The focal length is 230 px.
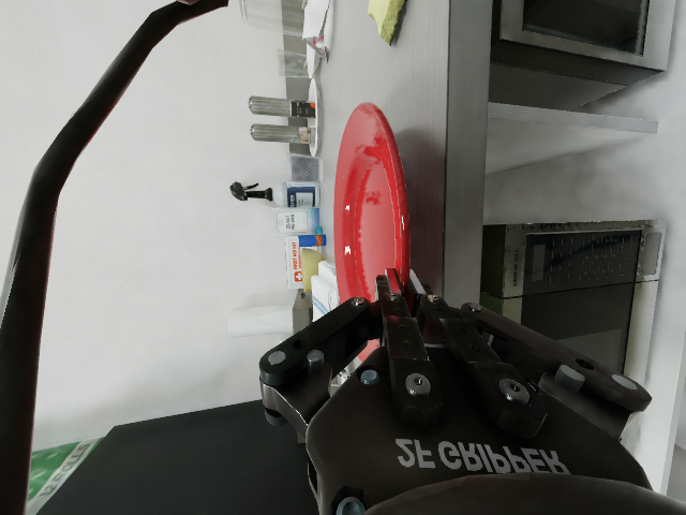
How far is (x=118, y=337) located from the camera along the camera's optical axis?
2.813 ft

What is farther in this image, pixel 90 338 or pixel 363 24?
pixel 90 338

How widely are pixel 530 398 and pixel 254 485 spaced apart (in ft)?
2.803

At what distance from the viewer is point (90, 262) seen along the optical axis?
0.809 metres

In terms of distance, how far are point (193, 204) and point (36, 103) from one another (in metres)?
0.506

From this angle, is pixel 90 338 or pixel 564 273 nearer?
pixel 564 273

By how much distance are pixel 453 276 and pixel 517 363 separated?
0.377ft

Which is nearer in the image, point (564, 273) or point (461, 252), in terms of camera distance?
point (461, 252)

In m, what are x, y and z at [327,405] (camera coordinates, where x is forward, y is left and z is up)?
(0.068, 0.004, -0.043)

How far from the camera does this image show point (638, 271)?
1.080 ft

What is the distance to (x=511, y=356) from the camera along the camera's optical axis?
9.7 centimetres

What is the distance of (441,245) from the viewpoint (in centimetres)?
20.2

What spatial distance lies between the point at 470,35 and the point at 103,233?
3.674ft

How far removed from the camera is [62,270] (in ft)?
2.602

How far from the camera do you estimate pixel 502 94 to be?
0.370m

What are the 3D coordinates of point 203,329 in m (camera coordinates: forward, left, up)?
(0.923, 0.552, -0.286)

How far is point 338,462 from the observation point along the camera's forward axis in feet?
0.177
